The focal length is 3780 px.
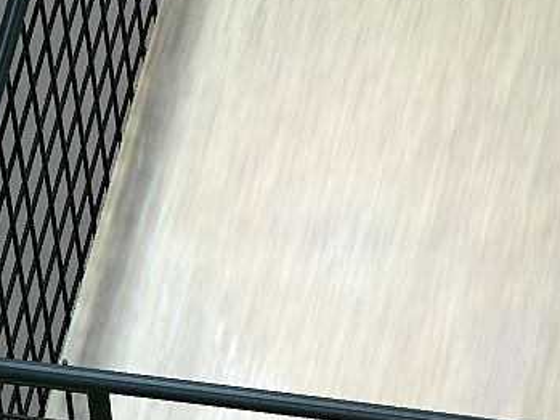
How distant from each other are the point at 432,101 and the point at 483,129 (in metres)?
0.014

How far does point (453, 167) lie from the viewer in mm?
836

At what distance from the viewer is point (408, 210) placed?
83.0 centimetres

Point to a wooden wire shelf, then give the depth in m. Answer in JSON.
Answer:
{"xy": [406, 289], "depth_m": 0.816}

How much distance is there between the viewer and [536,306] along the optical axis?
0.812m

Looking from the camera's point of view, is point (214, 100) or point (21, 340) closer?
point (214, 100)

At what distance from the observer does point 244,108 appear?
0.849 m

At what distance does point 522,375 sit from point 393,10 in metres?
0.106

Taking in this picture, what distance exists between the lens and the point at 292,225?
82.8 cm

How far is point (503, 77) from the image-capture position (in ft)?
2.794

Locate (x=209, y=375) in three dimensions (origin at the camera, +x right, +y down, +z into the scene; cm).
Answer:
(-1.5, 3.5, 80.5)

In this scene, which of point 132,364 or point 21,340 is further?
point 21,340

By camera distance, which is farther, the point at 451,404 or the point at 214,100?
the point at 214,100

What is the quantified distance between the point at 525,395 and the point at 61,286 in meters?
0.103

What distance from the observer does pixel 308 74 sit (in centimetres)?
85.5

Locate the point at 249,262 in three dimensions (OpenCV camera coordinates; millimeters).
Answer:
(-7, 11, 823)

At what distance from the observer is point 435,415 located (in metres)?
0.684

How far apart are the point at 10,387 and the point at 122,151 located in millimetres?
171
